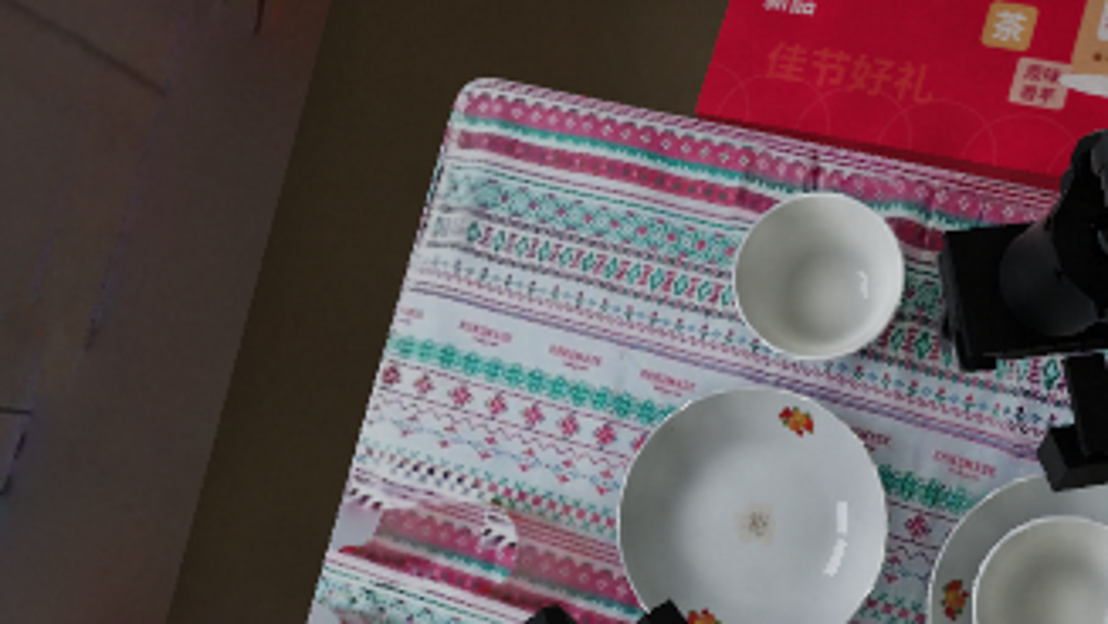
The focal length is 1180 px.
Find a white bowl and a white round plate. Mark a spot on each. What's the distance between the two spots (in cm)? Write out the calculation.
White bowl: pixel (814, 256), depth ≈ 80.1 cm
White round plate: pixel (784, 581), depth ≈ 77.8 cm
Offset in the image plane ≈ 21.8 cm
Depth offset = 80.1 - 77.8 = 2.3 cm
Distance = sqrt(offset in the image plane^2 + depth offset^2) = sqrt(21.8^2 + 2.3^2) = 21.9 cm
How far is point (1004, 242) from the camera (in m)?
0.596
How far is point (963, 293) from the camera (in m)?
0.587
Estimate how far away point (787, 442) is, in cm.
78.9
